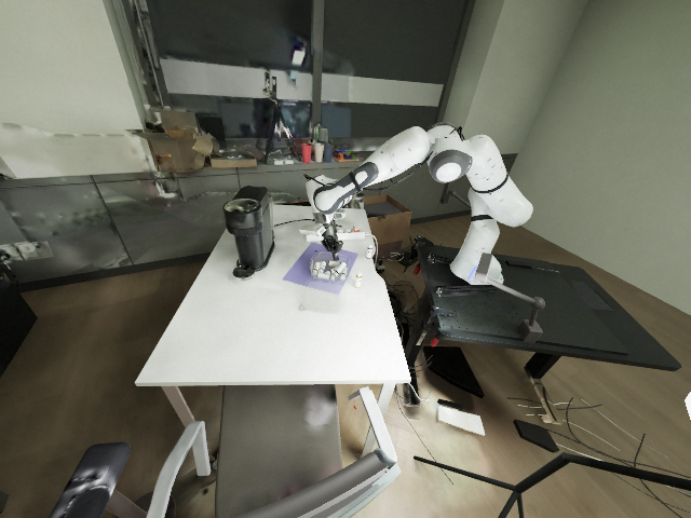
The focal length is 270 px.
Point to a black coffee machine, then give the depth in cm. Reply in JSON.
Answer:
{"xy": [239, 218], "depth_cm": 99.6}

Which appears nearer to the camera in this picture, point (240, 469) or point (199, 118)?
point (240, 469)

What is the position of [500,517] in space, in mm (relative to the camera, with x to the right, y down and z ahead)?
(487, 813, 848)

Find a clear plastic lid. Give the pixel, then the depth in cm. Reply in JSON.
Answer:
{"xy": [334, 295], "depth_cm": 107.5}

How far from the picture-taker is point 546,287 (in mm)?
1265

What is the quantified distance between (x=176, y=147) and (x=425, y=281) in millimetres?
1831

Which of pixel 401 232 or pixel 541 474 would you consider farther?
pixel 401 232

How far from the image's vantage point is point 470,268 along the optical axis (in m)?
1.12

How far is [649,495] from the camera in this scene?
1.26 meters

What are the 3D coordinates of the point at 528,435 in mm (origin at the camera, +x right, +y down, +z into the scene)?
(956, 922, 1409)

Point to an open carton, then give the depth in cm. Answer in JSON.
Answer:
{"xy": [172, 148], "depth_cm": 181.3}

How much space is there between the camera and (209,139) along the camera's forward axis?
1905 millimetres

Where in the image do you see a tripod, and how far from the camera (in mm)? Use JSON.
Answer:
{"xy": [274, 121], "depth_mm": 2100}

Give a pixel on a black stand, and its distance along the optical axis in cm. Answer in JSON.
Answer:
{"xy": [621, 469], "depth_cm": 59.2}

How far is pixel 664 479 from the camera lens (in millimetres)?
539

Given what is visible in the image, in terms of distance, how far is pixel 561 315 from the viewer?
1120mm

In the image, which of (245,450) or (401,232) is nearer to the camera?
(245,450)

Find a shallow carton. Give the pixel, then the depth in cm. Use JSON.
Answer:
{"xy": [240, 161], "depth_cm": 204.0}

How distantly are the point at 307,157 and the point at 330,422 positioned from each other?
1.95 meters

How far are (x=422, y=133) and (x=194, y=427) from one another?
1057 mm

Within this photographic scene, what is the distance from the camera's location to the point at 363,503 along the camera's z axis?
1.672 ft

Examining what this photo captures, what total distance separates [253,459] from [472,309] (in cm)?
94.4

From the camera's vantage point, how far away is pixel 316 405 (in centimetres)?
101.3
